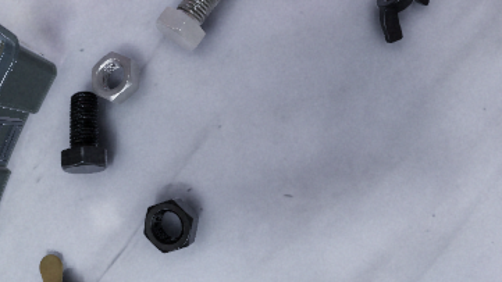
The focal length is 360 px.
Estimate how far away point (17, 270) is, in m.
0.179
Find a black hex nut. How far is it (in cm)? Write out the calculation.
Position in the image: (182, 213)
Edges: (163, 201), (179, 249)
Size in pixels = √((179 − 163)² + (249 − 201)²) = 51 px
Physical size ≈ 2.4 cm
Distance = focal length × physical size ÷ size in pixels = 360 × 2.4 ÷ 51 = 16.9 cm
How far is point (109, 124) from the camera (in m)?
0.176
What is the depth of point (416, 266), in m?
0.166
